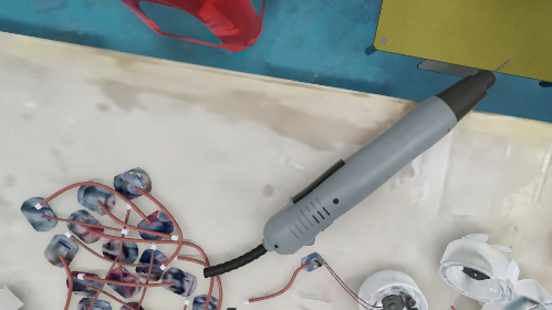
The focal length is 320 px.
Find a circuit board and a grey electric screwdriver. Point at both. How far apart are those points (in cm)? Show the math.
Circuit board: pixel (129, 182), depth ≈ 25.9 cm
Grey electric screwdriver: pixel (395, 150), depth ≈ 22.8 cm
Gap in the image plane ≈ 20.9 cm
Depth gap = 25.9 - 22.8 = 3.1 cm
Straight-line distance = √(gap in the image plane² + depth gap²) = √(20.9² + 3.1²) = 21.1 cm
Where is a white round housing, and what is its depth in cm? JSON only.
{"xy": [485, 264], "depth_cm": 23.3}
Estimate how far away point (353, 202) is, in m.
0.24
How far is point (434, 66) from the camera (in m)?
0.80
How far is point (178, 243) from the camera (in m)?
0.27
